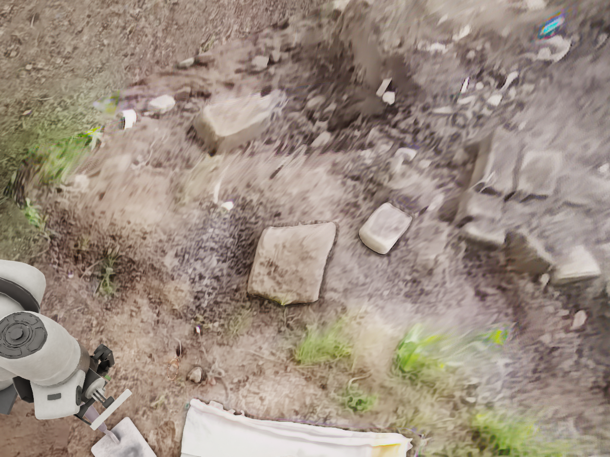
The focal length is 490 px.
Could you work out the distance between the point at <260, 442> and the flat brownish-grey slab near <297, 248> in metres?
~0.52 meters
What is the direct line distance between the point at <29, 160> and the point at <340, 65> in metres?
~1.23 meters
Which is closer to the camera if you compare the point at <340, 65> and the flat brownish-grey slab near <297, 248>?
the flat brownish-grey slab near <297, 248>
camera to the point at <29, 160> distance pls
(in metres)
~1.60 meters
